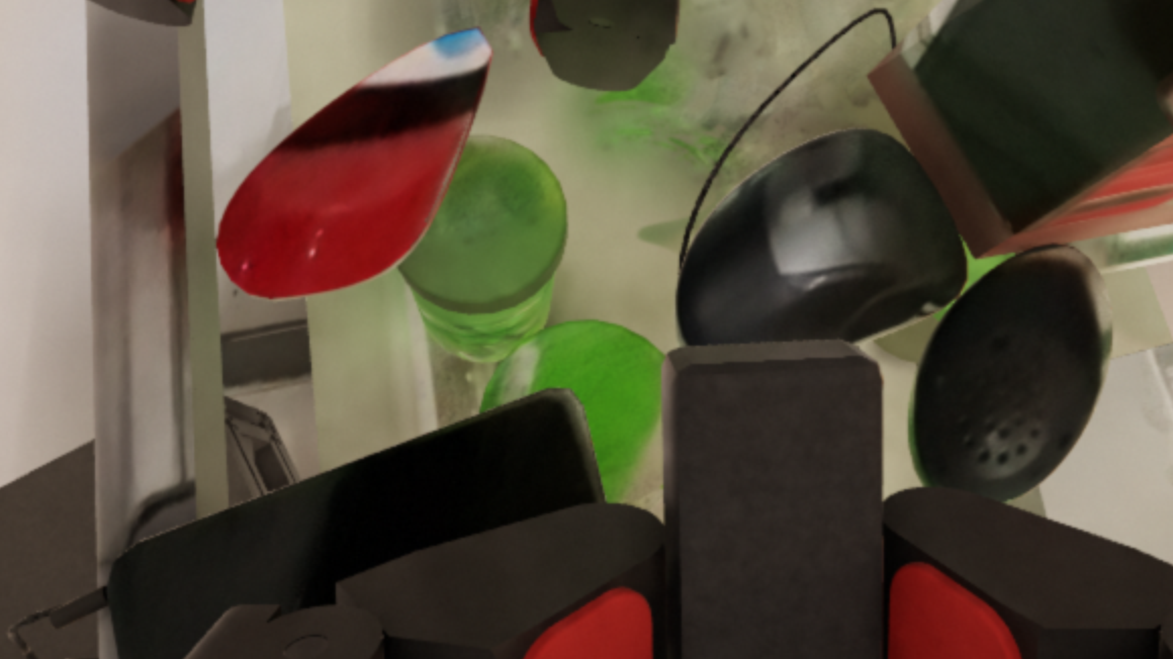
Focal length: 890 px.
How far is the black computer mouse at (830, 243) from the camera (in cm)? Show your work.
Physical size ≈ 12.8 cm
Edge pixels: (673, 305), (943, 200)
Size in pixels = √((943 − 673)² + (305 − 200)²) = 290 px
Depth = focal length × physical size / size in pixels = 890 × 12.8 / 290 = 39.3 cm
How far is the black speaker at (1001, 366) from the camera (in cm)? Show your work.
Physical size ≈ 7.9 cm
Edge pixels: (922, 350), (1104, 388)
Size in pixels = √((1104 − 922)² + (388 − 350)²) = 186 px
Depth = focal length × physical size / size in pixels = 890 × 7.9 / 186 = 37.8 cm
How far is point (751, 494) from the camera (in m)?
0.156
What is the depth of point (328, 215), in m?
0.356
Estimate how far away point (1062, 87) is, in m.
0.312
